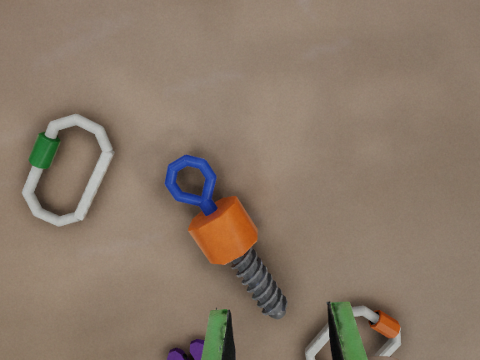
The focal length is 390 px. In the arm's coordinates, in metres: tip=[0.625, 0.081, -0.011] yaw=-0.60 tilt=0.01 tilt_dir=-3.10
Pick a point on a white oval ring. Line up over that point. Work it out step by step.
White oval ring: pixel (45, 140)
Going straight down, the gripper lands at: (275, 259)
Error right in the image ≈ -0.100 m
Error up in the image ≈ 0.076 m
Image right, in the arm's axes = (cos(yaw), sin(yaw)) = (cos(-0.60), sin(-0.60)) = (0.825, -0.565)
Image up, in the arm's axes = (-sin(yaw), cos(yaw)) = (0.565, 0.825)
Move = error right · image right + error up · image up = -0.100 · (0.825, -0.565) + 0.076 · (0.565, 0.825) = (-0.040, 0.119) m
New position = tip + move = (0.625, 0.081) + (-0.040, 0.119) = (0.585, 0.200) m
Length of the move = √((-0.040)² + 0.119²) = 0.126 m
Lined up before moving (within 0.02 m)? 0.126 ≥ 0.02, so no
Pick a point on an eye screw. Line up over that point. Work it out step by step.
Eye screw: pixel (216, 228)
Going straight down, the gripper lands at: (275, 259)
Error right in the image ≈ -0.024 m
Error up in the image ≈ 0.032 m
Image right, in the arm's axes = (cos(yaw), sin(yaw)) = (cos(-0.60), sin(-0.60)) = (0.825, -0.565)
Image up, in the arm's axes = (-sin(yaw), cos(yaw)) = (0.565, 0.825)
Move = error right · image right + error up · image up = -0.024 · (0.825, -0.565) + 0.032 · (0.565, 0.825) = (-0.002, 0.040) m
New position = tip + move = (0.625, 0.081) + (-0.002, 0.040) = (0.623, 0.121) m
Length of the move = √((-0.002)² + 0.040²) = 0.040 m
Lined up before moving (within 0.02 m)? 0.040 ≥ 0.02, so no
